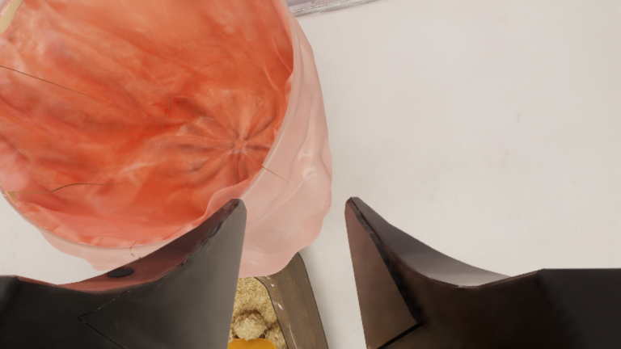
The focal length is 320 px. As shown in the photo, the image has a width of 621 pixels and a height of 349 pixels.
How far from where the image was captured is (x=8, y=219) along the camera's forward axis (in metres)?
0.501

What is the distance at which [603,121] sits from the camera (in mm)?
413

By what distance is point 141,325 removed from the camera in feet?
0.199

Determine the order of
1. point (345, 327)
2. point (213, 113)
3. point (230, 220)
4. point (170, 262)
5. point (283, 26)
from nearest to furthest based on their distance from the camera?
point (170, 262) → point (230, 220) → point (283, 26) → point (345, 327) → point (213, 113)

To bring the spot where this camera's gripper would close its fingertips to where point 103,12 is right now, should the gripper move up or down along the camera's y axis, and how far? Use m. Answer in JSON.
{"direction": "up", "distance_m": 0.144}

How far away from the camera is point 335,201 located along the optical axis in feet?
1.455

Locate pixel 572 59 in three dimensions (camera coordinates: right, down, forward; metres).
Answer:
(0.343, -0.151, 0.426)

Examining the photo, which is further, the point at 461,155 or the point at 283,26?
the point at 461,155

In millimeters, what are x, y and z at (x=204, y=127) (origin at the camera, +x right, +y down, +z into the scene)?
(-146, -65, 446)

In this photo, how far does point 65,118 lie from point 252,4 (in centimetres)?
20.3

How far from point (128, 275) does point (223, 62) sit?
1.254 feet

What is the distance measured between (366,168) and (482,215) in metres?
0.159

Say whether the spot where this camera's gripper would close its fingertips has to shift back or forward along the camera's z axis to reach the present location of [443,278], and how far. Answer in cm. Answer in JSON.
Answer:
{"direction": "back", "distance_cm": 8.0}

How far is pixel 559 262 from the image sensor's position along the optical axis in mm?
402

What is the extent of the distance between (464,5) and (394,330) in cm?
49.8

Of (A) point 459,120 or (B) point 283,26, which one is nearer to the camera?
(B) point 283,26

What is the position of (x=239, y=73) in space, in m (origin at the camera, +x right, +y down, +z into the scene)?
(-0.093, -0.133, 0.424)

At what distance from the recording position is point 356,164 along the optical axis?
44.5 cm

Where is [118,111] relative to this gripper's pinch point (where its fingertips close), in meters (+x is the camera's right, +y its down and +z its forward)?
(-0.190, -0.072, 0.188)

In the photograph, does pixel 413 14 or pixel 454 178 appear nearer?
pixel 454 178

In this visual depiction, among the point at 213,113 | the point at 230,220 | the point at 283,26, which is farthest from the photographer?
the point at 213,113

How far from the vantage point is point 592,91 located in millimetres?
419

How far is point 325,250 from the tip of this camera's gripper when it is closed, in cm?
31.1

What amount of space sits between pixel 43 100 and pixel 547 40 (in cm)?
57.8

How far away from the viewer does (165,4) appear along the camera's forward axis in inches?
11.47

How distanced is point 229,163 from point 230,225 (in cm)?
32.7

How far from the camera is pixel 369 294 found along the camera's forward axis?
111 millimetres
